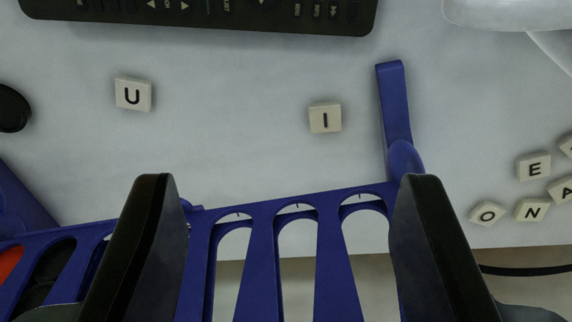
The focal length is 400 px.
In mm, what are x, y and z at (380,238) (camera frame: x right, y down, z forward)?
(75, 62, 318)

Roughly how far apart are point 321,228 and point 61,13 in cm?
15.6

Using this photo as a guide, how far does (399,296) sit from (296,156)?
0.12 metres

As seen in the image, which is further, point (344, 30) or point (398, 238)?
point (344, 30)

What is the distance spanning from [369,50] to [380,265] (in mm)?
249

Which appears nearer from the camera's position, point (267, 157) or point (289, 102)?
point (289, 102)

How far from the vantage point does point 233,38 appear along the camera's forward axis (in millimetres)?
215

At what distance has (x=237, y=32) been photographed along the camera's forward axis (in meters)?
0.21

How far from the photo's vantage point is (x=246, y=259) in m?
0.19

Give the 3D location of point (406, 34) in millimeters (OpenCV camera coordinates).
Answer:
(64, -67, 212)

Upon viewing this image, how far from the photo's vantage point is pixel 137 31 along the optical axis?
213mm

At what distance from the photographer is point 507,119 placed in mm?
245

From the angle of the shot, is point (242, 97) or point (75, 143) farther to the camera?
point (75, 143)

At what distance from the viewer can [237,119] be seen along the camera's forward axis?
0.25 metres

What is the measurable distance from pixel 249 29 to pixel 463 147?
16.0cm

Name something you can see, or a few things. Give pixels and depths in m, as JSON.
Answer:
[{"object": "letter tile", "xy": [560, 186], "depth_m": 0.272}, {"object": "black power cord", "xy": [503, 273], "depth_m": 0.334}, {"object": "blue gameboard", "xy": [329, 264], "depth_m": 0.180}]

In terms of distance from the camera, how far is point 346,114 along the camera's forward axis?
244mm

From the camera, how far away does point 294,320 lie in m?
0.36
